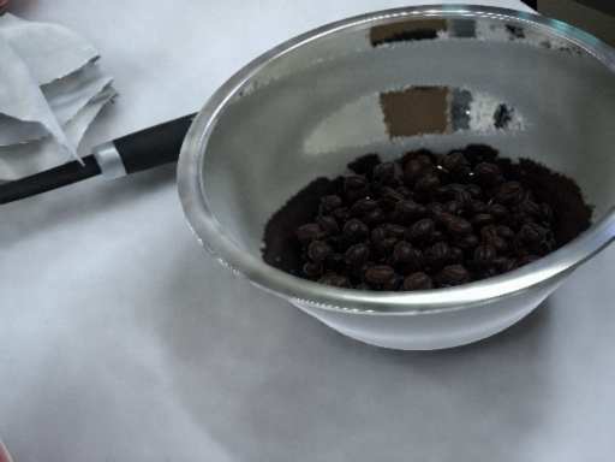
depth of the black serving spoon at [130, 155]
1) 254 mm
2) 546 mm
2)
Going by depth from the camera, is the point at [425, 1] the nearer one relative to the point at [431, 250]?
1) No
2) Yes
1)
In the actual world, the point at [431, 250] is how far from the black serving spoon at [130, 155]?
1) 45 mm
2) 88 mm
3) 170 mm
3)
what depth is the point at [57, 397] at
1) 465 mm
2) 970 mm
1)
Say the depth of the point at [7, 379].
1) 478 mm
2) 762 mm
1)
How far from the camera would you say the point at [574, 35] is?
1) 470 mm
2) 953 mm
1)
Work out how much farther the point at [149, 49] lies from the camera than the point at [507, 219] does.
1) 78 mm
2) 120 mm
3) 183 mm
4) 281 mm
3)
